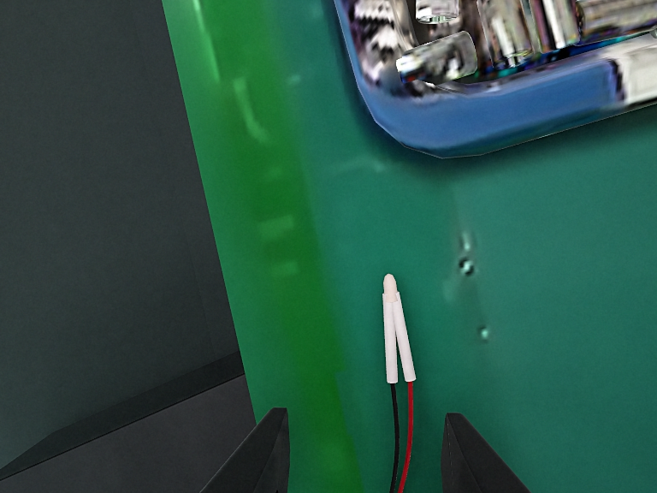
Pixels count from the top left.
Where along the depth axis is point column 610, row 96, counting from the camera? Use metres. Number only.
0.114
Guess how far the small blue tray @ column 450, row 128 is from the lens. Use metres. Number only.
0.116
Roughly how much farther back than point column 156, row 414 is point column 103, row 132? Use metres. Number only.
0.228
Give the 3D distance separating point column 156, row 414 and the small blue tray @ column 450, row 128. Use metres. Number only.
0.655
